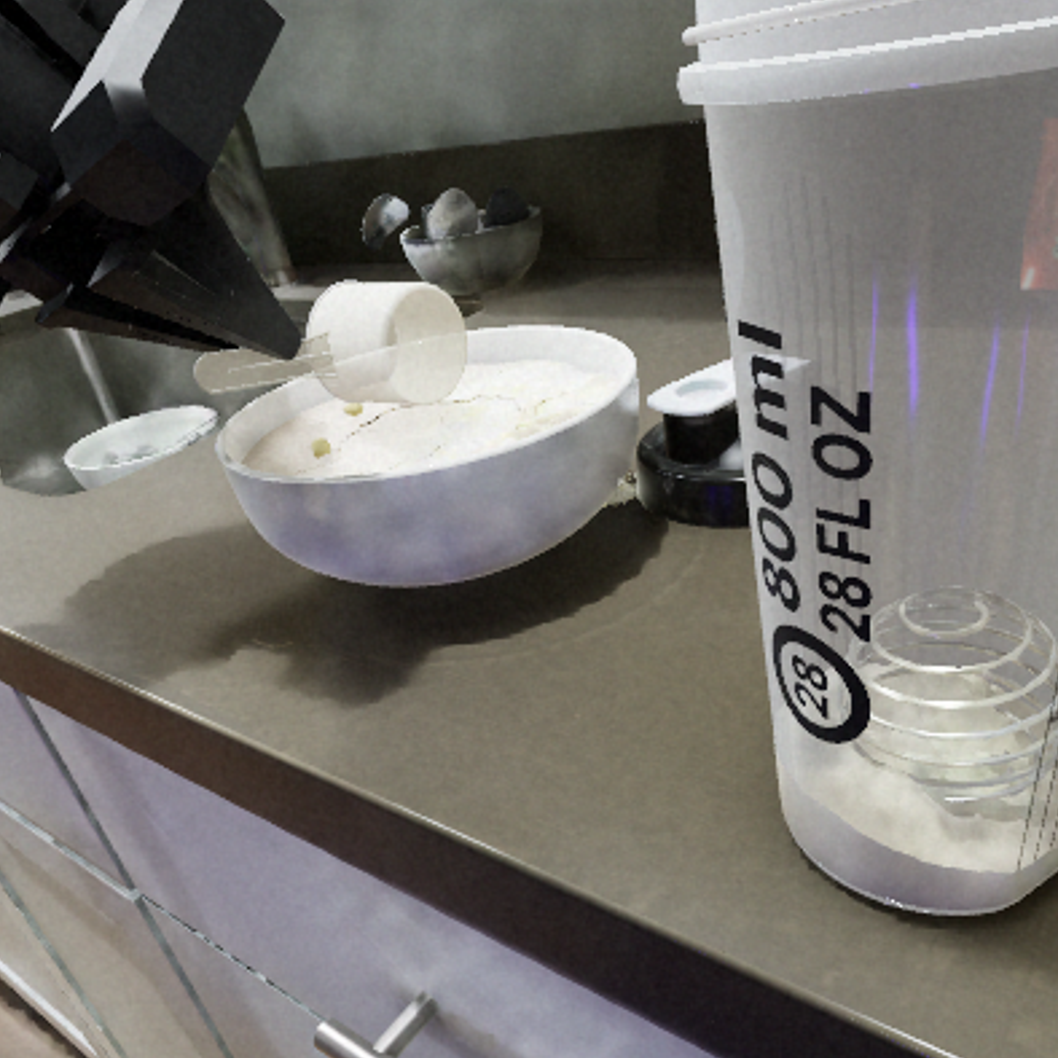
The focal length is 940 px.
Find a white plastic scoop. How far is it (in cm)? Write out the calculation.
Pixel: (382, 326)
Opposite edges: (330, 287), (330, 394)
Apparent size = 394 - 287 = 107 px
Real size: about 4.0 cm
Depth = focal length * real size / apparent size = 940 * 4.0 / 107 = 35.1 cm
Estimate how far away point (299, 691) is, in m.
0.329
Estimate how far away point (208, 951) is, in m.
0.528
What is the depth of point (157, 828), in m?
0.460
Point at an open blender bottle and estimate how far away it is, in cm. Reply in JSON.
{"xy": [941, 385], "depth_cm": 14.0}
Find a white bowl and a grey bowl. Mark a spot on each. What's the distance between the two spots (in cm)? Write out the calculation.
White bowl: at (417, 522), depth: about 30.9 cm
Grey bowl: at (479, 259), depth: about 78.4 cm
Difference across the image: about 27.6 cm
Depth difference = 78.4 - 30.9 = 47.5 cm
Total distance = sqrt(difference across the image^2 + depth difference^2) = sqrt(27.6^2 + 47.5^2) = 54.9 cm
